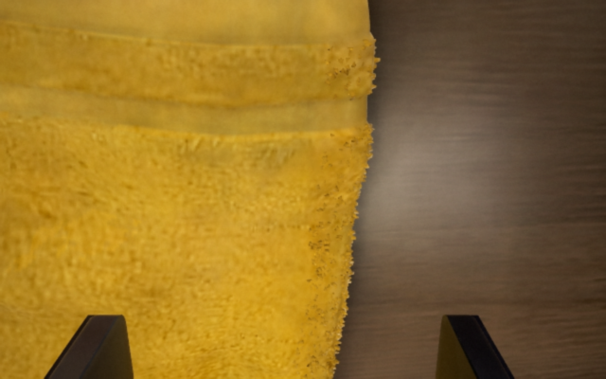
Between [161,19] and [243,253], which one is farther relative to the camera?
[243,253]

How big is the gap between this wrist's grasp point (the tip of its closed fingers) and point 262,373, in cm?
7.7

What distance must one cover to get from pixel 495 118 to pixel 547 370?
126mm

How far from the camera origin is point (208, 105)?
5.76 inches

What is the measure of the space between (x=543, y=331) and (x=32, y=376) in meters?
0.20

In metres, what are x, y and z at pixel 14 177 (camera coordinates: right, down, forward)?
(-0.087, -0.004, 0.154)

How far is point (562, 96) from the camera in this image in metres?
0.19

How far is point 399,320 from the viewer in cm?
21.4

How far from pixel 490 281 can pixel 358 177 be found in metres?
0.08

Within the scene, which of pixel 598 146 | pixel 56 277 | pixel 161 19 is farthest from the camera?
pixel 598 146

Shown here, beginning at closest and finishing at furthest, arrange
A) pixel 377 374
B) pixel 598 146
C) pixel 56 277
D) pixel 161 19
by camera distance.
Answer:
pixel 161 19
pixel 56 277
pixel 598 146
pixel 377 374

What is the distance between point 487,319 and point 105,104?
0.572 feet

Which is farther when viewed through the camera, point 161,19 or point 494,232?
point 494,232

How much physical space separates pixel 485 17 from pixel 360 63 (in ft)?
0.18

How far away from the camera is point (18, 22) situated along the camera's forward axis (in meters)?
0.14

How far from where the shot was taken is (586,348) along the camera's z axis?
0.757 ft

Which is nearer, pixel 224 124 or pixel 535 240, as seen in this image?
pixel 224 124

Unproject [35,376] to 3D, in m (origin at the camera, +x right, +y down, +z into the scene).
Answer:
(-0.091, 0.064, 0.173)

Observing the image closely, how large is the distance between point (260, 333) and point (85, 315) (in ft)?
0.19

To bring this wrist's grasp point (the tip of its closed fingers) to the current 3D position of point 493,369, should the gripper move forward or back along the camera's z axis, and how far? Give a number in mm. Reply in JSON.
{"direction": "back", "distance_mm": 30}

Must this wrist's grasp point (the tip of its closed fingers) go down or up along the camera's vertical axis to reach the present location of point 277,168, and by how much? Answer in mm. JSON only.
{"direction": "up", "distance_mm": 41}

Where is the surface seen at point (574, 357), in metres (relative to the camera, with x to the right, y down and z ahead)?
(0.124, 0.077, 0.232)

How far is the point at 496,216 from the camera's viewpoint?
20.1cm

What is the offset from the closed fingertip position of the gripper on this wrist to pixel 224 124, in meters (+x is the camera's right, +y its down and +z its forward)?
(-0.019, -0.054, 0.029)

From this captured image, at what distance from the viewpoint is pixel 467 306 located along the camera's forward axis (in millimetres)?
215

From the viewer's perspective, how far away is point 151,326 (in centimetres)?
16.9

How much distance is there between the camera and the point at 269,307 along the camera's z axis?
0.18 m
